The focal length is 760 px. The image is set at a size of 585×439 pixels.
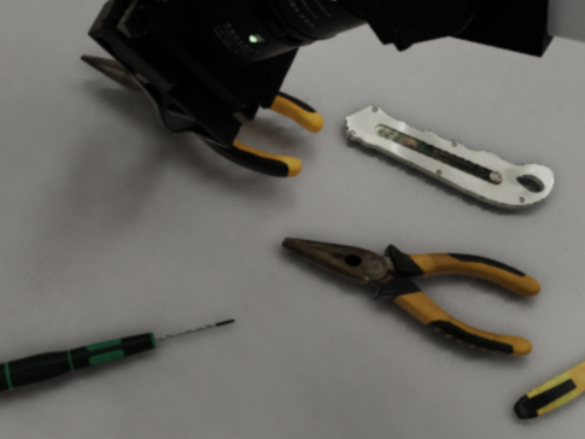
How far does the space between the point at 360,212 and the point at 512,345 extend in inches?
4.86

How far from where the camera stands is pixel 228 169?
49.6cm

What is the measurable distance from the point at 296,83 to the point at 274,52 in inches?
6.11

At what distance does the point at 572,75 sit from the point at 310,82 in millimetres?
189

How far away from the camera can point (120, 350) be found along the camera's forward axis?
432mm

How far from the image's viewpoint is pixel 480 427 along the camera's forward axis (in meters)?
0.455

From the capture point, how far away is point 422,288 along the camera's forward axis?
1.584 ft

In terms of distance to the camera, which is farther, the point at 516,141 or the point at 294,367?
the point at 516,141

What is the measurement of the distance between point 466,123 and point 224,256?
0.194 m

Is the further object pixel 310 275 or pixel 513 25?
pixel 310 275

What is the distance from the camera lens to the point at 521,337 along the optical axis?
1.573 feet

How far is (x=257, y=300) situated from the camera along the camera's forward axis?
1.528 feet

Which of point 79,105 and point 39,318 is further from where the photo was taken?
point 79,105

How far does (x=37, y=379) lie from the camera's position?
1.375 ft

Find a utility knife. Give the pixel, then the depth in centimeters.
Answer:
[458, 169], 50.8 centimeters

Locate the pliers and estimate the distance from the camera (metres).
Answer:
(416, 304), 0.463 metres

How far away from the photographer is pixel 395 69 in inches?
21.30

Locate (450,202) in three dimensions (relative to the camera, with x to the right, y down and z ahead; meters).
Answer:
(0.103, -0.011, 0.508)

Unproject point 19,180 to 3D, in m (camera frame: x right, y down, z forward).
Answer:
(-0.175, -0.025, 0.475)
